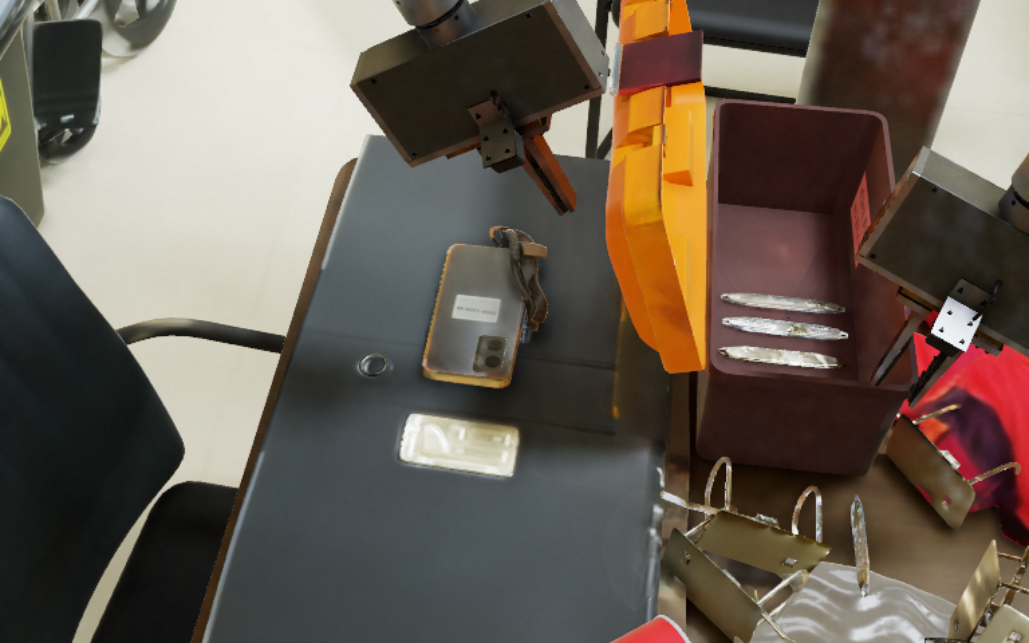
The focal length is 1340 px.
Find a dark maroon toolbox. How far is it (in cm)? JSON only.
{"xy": [797, 162], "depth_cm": 135.6}
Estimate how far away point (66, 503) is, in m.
1.34
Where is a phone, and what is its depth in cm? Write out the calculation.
Pixel: (468, 355)
Edge pixels: (438, 295), (543, 320)
Apparent size = sqrt((543 - 438)^2 + (320 - 295)^2) = 108 px
Actual size ≈ 10.2 cm
Depth = focal length * actual size / apparent size = 1340 * 10.2 / 108 = 126.6 cm
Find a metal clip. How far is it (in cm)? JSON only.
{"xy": [732, 533], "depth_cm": 105.8}
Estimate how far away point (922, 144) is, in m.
1.42
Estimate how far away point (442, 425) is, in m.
1.14
